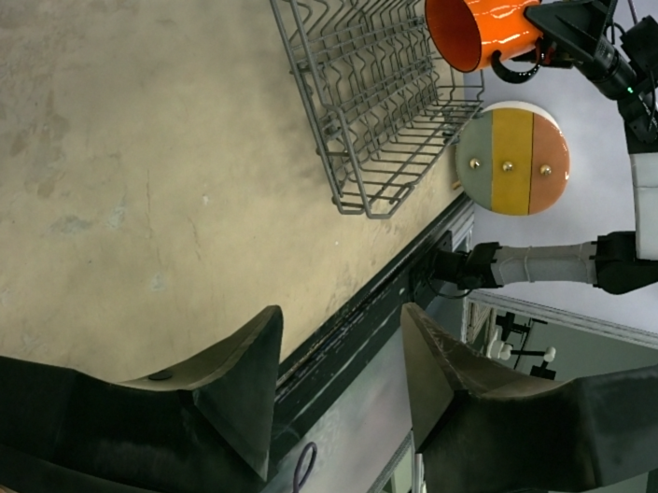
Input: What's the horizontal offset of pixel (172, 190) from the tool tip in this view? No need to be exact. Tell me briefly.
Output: 6 inches to the left or so.
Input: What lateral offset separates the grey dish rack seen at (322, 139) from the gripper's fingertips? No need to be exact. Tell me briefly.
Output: Around 1 inch to the left.
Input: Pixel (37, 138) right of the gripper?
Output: No
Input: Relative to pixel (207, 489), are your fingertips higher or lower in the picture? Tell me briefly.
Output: The fingertips are higher in the picture.
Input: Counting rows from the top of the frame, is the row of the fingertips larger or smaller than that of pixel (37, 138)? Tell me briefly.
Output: The row number is larger for the fingertips.
